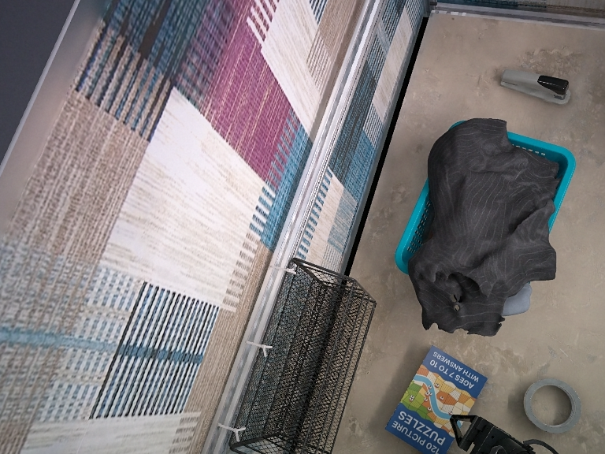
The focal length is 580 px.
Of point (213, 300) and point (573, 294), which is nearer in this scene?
point (213, 300)

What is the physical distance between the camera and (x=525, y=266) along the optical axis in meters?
1.06

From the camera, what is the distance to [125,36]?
537mm

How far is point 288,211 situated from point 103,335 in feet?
1.56

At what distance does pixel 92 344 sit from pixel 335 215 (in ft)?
2.44

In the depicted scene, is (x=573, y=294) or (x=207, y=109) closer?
(x=207, y=109)

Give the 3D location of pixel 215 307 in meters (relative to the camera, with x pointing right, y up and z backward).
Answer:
(-0.126, -0.116, -0.845)

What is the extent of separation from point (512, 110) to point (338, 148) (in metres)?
0.43

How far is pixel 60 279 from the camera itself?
0.54 meters

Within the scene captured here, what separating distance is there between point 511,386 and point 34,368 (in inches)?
36.80

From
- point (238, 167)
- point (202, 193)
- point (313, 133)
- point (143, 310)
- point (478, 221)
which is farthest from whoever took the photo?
point (478, 221)

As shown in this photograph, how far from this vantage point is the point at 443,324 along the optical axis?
1097 mm

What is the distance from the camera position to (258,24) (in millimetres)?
747

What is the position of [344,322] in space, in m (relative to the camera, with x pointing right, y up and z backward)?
(0.070, -0.159, -0.967)

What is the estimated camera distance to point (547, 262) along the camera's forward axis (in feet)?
3.48

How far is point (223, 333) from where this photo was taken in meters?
0.90

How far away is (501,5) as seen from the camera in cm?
143.3
